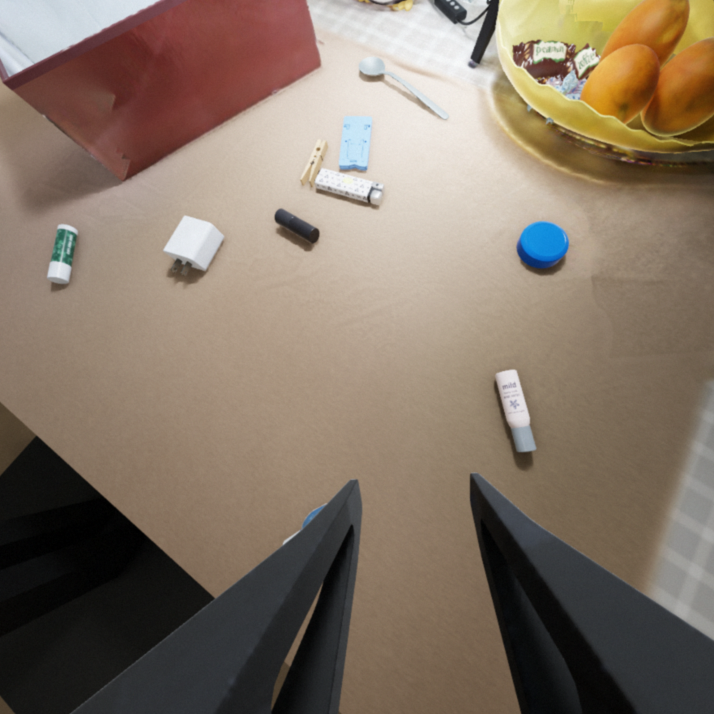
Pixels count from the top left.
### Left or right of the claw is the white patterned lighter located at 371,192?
left

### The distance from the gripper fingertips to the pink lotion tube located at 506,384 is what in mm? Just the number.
174

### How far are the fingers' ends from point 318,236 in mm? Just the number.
299

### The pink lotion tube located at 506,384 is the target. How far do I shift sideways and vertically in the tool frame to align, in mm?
90 to the right and 22 down

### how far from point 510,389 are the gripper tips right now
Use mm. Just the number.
174

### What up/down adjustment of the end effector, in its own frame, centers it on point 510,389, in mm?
25 down

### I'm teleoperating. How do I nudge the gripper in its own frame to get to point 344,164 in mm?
79 to the left, 198 up and 307 forward

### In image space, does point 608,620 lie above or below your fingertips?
below

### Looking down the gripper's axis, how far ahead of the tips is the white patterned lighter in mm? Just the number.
279

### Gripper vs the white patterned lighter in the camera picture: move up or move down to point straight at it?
up

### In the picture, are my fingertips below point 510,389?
yes

